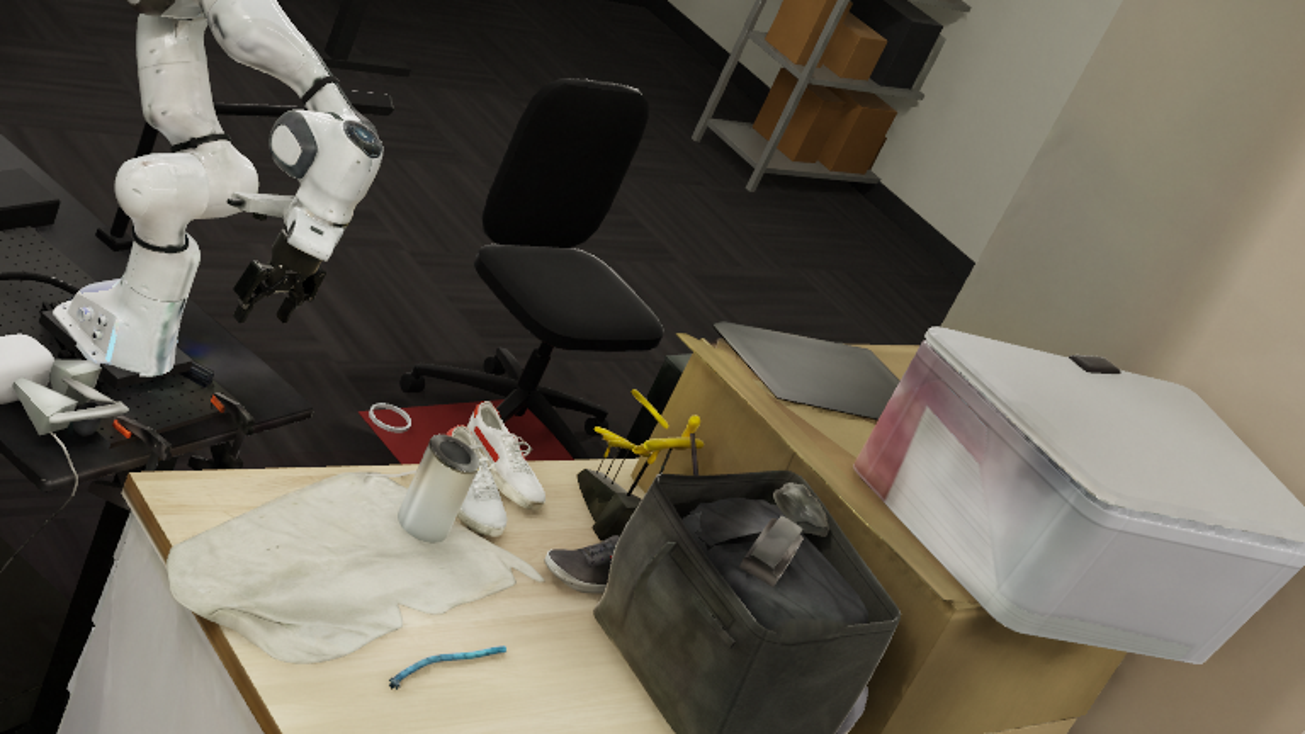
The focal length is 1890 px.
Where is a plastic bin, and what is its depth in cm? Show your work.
Location: (1118, 498)
Edge pixels: (926, 331), (1225, 640)
Apparent size = √((1225 - 926)² + (640 - 331)²) = 430 px
True size ≈ 71.4 cm
Depth = focal length · true size / apparent size = 1890 · 71.4 / 430 = 313.8 cm
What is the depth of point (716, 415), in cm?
343.9
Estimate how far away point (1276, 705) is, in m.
3.338
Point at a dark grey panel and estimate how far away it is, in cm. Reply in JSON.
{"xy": [855, 374], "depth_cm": 360.3}
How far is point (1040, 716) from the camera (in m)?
3.453
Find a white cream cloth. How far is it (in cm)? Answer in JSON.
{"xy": [333, 595], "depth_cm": 293.1}
